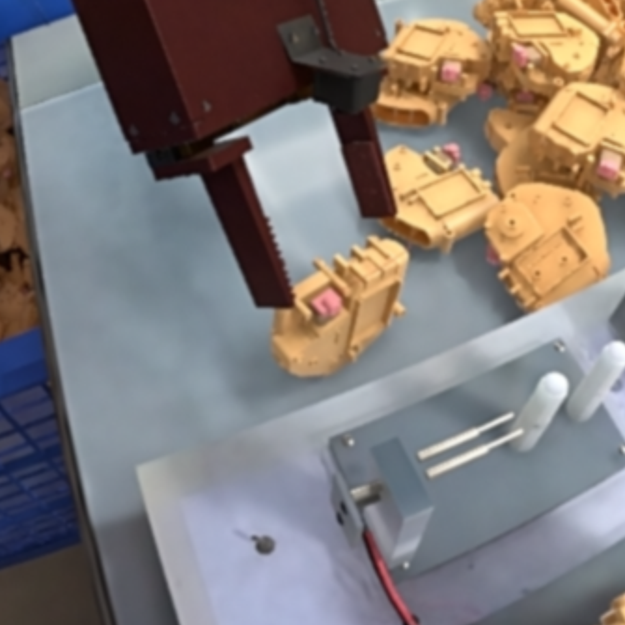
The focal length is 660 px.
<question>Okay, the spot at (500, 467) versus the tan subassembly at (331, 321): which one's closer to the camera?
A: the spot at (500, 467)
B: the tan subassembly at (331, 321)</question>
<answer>A: the spot at (500, 467)</answer>
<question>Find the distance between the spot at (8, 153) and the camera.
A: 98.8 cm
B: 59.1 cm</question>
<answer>A: 98.8 cm</answer>
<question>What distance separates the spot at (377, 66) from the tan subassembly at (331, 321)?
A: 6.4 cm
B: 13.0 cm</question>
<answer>B: 13.0 cm</answer>
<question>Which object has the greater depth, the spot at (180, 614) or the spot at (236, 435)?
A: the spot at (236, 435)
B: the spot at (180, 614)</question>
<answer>A: the spot at (236, 435)</answer>
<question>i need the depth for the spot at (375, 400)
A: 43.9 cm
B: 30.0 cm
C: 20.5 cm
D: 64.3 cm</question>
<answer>B: 30.0 cm</answer>
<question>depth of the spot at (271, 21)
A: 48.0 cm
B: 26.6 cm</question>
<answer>B: 26.6 cm</answer>
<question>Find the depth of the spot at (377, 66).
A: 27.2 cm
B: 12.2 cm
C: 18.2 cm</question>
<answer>A: 27.2 cm</answer>
